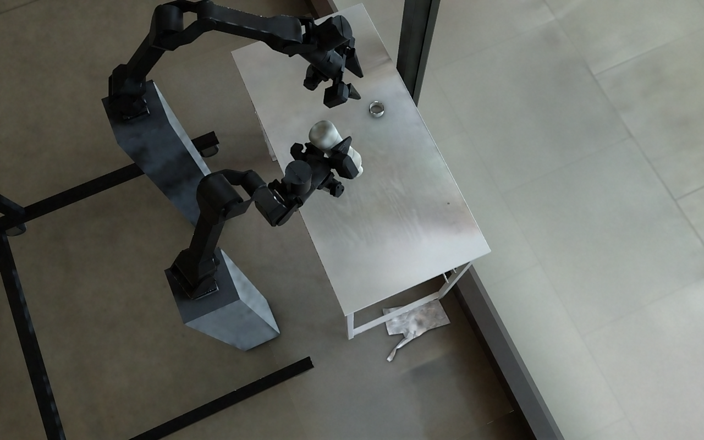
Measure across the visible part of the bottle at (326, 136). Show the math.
True span: about 6.9 cm
Edges: (313, 126), (336, 144)
Span in the image = sqrt((336 - 313)^2 + (144 - 126)^2) = 29 px
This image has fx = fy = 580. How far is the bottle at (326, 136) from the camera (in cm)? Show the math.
Distance from the camera = focal length * true span / span in the image = 580 * 6.9 / 29 = 138.0 cm
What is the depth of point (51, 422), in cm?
191.3
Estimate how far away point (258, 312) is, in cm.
166.7
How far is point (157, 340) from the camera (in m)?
2.119
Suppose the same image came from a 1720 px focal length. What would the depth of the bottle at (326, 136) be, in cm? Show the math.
Distance from the camera = focal length * true span / span in the image = 1720 * 6.9 / 29 = 409.2 cm
